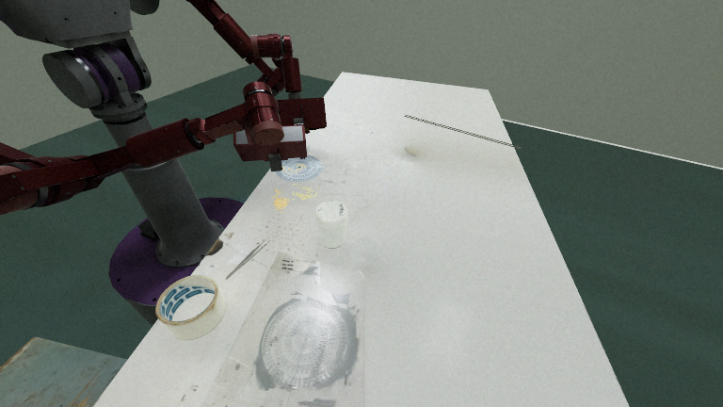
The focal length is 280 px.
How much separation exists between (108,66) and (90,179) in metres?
0.342

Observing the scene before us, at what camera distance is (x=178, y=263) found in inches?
41.74

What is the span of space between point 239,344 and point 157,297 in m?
0.726

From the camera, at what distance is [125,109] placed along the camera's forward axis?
0.726m

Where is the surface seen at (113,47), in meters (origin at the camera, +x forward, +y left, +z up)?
(0.689, 0.613, 0.385)

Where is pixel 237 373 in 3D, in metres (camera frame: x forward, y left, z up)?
(0.424, 0.188, -0.259)

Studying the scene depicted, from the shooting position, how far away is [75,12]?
1.865ft

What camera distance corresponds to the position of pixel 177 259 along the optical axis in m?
1.054

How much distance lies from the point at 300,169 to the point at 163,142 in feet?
1.234

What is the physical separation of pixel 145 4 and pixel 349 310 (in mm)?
908

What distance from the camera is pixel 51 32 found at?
0.555 metres

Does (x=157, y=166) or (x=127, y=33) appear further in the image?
(x=157, y=166)

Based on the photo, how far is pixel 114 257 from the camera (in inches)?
42.16

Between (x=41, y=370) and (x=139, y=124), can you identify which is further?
(x=139, y=124)

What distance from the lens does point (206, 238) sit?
3.579 feet

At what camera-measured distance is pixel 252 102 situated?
18.93 inches

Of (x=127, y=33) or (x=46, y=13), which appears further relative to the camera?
(x=127, y=33)

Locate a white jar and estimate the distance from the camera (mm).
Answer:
(335, 238), 590 mm
